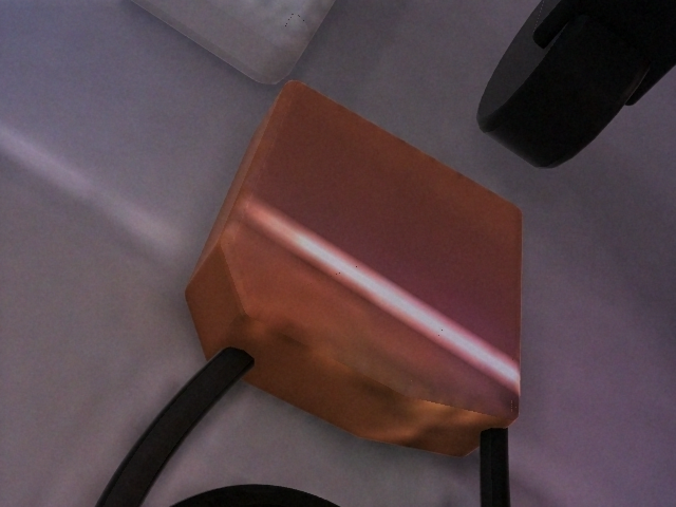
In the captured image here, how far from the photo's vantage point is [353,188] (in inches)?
11.33

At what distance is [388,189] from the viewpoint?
0.966 feet

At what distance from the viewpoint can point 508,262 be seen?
0.302 meters

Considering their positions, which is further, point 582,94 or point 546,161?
point 546,161

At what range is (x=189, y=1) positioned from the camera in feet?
1.044

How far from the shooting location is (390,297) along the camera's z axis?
0.271m

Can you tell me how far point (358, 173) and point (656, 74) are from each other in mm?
114

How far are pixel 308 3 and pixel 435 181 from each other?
75 mm

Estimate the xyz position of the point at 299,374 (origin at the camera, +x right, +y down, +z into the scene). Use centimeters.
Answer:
(-1.0, 3.2, 26.0)

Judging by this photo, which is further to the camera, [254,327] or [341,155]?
[341,155]

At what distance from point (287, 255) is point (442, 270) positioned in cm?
5.0

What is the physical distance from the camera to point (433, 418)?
0.875 ft

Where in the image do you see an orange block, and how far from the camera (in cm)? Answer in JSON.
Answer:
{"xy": [358, 334], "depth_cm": 25.9}

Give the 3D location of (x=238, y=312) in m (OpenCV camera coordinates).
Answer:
(-0.025, 0.015, 0.249)

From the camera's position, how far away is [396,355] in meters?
0.261

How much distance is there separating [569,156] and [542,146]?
0.010m

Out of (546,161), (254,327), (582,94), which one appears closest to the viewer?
(254,327)

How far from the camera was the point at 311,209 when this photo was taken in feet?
0.903
